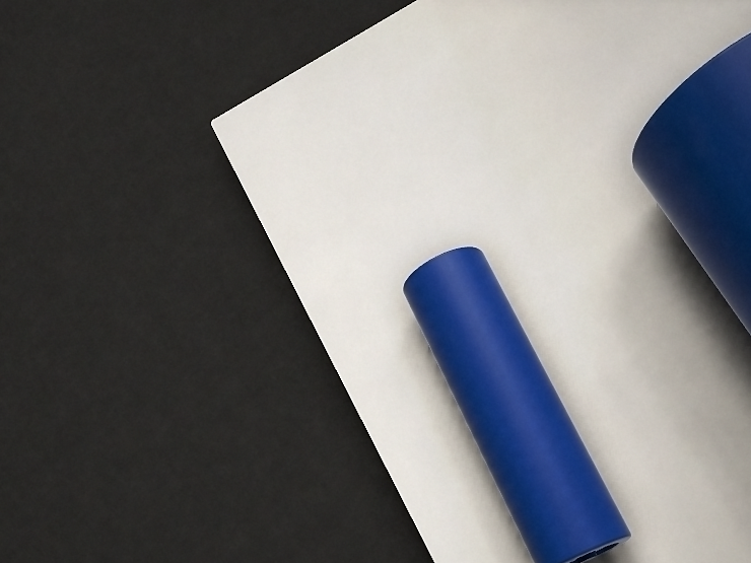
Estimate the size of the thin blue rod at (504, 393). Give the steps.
Real size: about 5.0 cm
Edges: (436, 256), (588, 560)
Apparent size = sqrt((588 - 436)^2 + (560 - 256)^2) = 340 px
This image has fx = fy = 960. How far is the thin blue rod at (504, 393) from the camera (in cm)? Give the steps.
Distance from the camera = focal length * real size / apparent size = 960 * 5.0 / 340 = 14.1 cm
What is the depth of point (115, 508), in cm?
17.3
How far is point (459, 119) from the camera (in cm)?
16.7
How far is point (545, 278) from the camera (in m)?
0.156
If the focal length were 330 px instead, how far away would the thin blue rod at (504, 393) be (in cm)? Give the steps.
Distance from the camera = focal length * real size / apparent size = 330 * 5.0 / 340 = 4.9 cm
